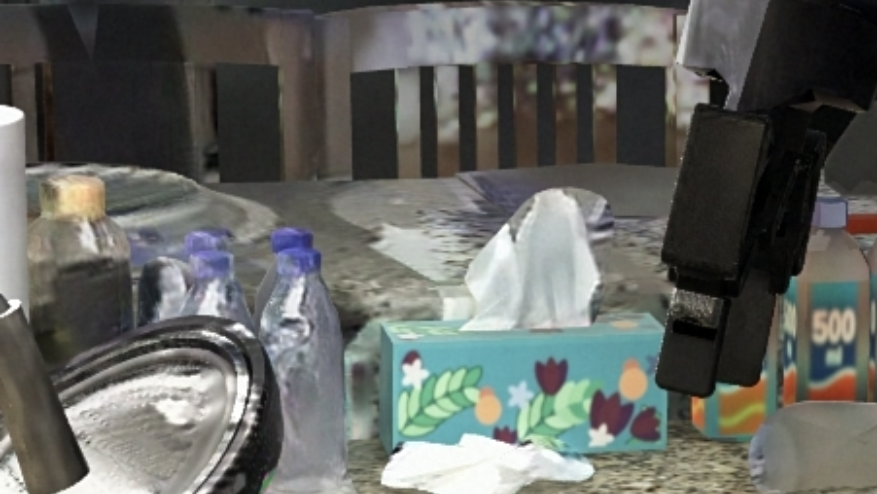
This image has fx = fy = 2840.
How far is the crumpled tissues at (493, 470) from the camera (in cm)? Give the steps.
Real size ≈ 16.0 cm
Edge pixels: (385, 468), (592, 473)
Size in the image = √((592 - 385)² + (473 - 468)²) = 207 px
Distance = focal length · real size / size in the image = 2840 · 16.0 / 207 = 219.5 cm
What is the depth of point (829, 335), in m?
2.26
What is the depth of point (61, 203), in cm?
207.7
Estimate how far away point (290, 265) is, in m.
2.08
